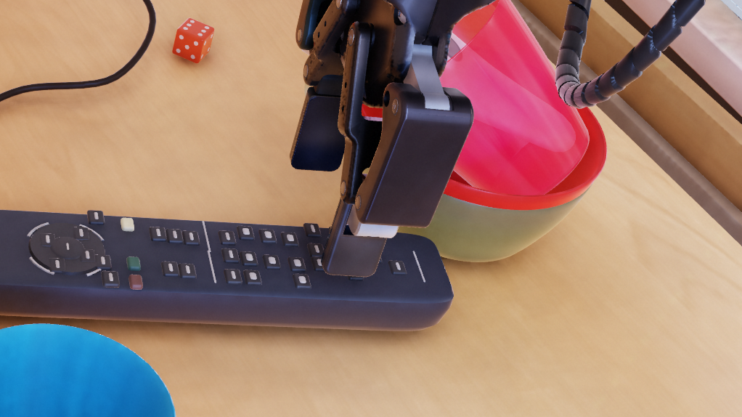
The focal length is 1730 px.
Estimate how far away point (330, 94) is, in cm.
71.9
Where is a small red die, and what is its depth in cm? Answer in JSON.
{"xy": [194, 49], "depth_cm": 86.7}
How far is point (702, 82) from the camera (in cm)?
113.5
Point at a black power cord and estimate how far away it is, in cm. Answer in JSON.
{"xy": [107, 80], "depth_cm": 81.6}
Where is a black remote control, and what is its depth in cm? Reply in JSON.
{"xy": [21, 273], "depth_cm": 67.6}
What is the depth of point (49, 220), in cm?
70.5
